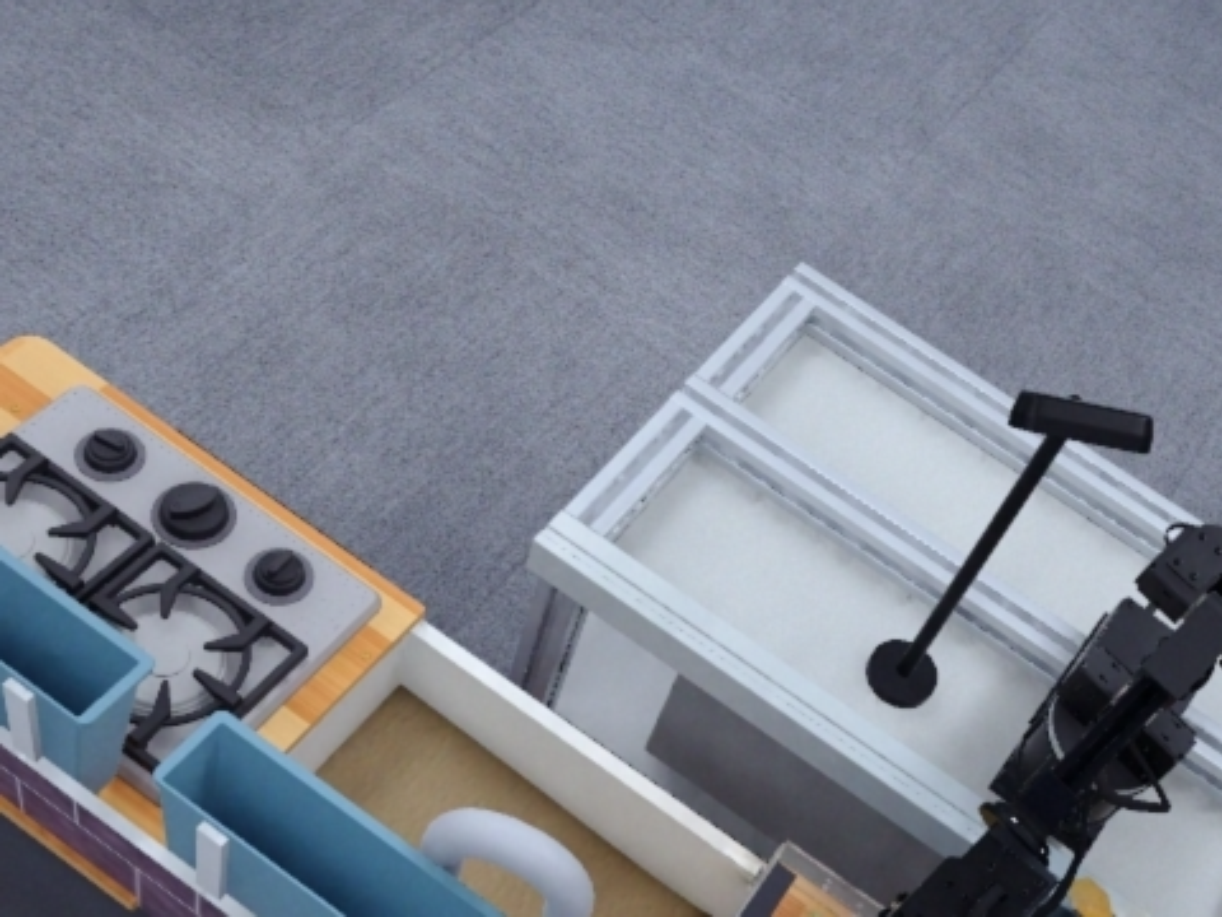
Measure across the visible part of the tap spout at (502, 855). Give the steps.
Physical size ≈ 10.0 cm
Endpoints: (430, 823), (592, 895)
Apparent size = √((592 − 430)² + (895 − 823)²) = 177 px
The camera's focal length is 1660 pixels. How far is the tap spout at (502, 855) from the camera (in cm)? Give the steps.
Depth = focal length × physical size / apparent size = 1660 × 10.0 / 177 = 93.8 cm
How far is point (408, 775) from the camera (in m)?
1.253
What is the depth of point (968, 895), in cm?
88.6
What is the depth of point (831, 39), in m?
2.692
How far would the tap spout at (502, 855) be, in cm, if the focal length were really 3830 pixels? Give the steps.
Depth = focal length × physical size / apparent size = 3830 × 10.0 / 177 = 216.4 cm
